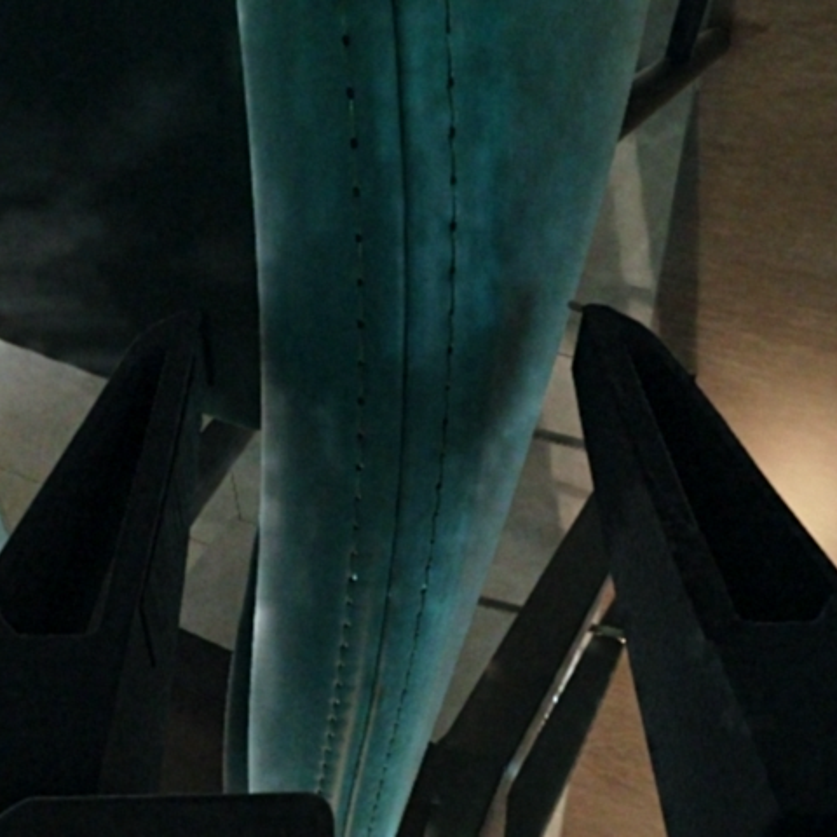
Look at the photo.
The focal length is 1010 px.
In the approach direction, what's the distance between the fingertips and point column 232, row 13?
Point column 232, row 13: 23.8 cm.
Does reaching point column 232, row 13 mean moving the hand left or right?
Left!
